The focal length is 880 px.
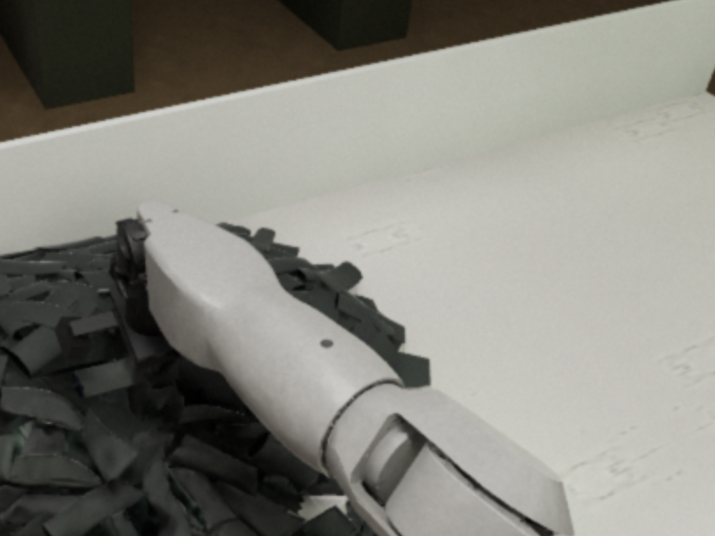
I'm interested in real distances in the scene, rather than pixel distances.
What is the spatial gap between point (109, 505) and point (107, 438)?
82mm

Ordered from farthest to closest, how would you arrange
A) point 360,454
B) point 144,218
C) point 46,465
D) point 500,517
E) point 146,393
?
1. point 146,393
2. point 46,465
3. point 144,218
4. point 360,454
5. point 500,517

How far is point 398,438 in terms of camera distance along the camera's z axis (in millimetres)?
650

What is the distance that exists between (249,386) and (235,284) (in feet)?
0.33

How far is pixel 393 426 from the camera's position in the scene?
0.66 meters

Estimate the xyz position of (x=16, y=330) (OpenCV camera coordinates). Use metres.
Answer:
(-0.425, 0.079, 1.063)

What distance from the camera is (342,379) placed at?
26.46 inches

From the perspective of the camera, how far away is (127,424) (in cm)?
107.7

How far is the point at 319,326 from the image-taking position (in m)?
0.72

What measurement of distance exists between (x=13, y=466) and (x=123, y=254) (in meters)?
0.28

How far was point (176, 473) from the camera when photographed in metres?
1.04

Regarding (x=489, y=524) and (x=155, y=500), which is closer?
(x=489, y=524)

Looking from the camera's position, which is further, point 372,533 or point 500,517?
point 372,533

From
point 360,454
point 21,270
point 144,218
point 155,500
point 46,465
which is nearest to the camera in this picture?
point 360,454

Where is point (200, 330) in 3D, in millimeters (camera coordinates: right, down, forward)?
(-137, 55, 764)

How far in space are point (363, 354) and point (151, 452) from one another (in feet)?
1.48

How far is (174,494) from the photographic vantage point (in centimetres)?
108.5

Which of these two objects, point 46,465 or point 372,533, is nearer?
point 46,465

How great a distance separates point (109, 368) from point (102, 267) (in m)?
0.25

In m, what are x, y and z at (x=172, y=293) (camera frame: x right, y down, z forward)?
(-0.165, 0.023, 0.777)

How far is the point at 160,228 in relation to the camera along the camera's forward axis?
0.83 meters

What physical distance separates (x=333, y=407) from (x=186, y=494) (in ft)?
1.45

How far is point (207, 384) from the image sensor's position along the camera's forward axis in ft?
3.64
